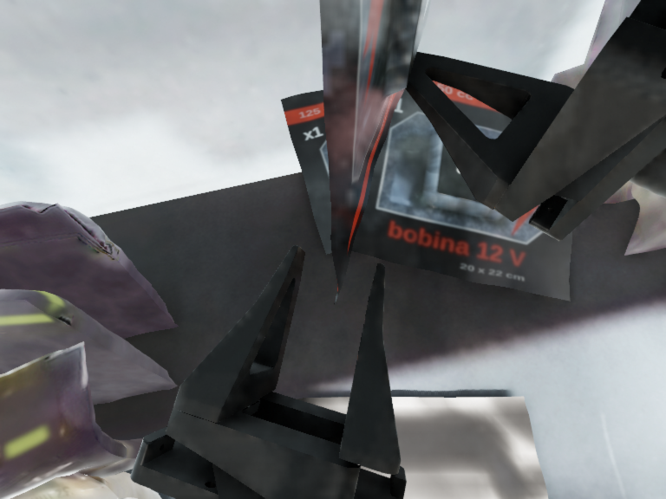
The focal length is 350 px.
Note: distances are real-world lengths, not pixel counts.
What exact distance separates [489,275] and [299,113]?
0.28 meters

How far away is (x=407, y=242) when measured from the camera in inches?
11.77

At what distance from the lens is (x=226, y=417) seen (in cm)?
13.1

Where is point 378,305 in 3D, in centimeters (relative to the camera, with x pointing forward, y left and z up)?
(14.4, -1.9, -2.3)

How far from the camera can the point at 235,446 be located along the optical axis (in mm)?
122

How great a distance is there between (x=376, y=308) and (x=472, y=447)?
181 millimetres

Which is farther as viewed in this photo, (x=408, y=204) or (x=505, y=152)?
(x=408, y=204)

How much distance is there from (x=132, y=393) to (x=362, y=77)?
30.5 centimetres

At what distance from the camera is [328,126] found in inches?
3.42

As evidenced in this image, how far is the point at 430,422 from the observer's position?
0.27m

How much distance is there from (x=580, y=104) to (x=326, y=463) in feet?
0.44

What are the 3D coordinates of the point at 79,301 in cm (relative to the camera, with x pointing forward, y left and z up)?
(26.0, 18.9, -3.9)

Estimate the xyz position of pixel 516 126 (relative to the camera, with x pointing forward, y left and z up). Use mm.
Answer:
(144, -76, 51)

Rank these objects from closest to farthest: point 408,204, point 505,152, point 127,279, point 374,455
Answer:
point 374,455, point 505,152, point 127,279, point 408,204

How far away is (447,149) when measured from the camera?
152mm

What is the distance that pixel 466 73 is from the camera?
15.8 centimetres

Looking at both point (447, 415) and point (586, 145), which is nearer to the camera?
point (586, 145)

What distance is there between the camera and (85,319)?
0.20m

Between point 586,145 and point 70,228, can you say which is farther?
point 70,228

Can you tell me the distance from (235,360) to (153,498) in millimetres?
179

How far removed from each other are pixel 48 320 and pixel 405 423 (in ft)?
0.79

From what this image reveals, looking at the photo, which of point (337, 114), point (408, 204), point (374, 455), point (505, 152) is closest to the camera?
point (337, 114)

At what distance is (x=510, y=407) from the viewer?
0.27 metres
